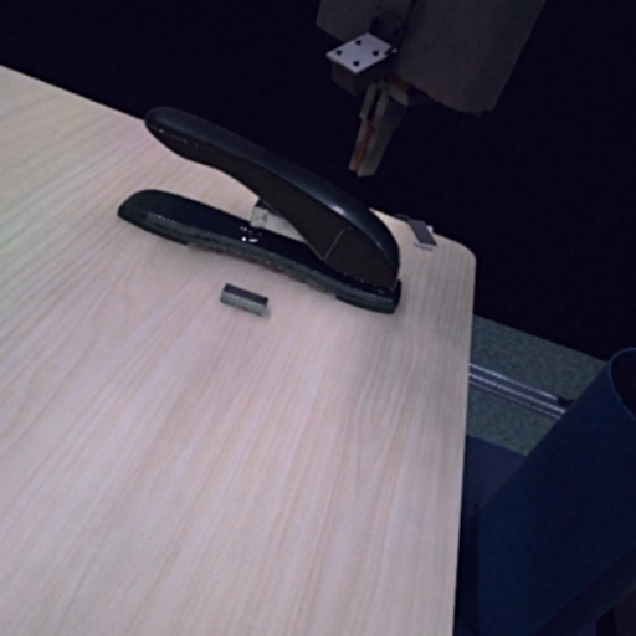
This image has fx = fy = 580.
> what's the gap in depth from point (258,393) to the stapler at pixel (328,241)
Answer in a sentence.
I'd say 77 millimetres.
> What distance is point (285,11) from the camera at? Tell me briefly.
Approximately 1299 millimetres.
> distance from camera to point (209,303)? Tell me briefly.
429 millimetres from the camera.
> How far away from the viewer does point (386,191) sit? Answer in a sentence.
It's 1546 millimetres away.
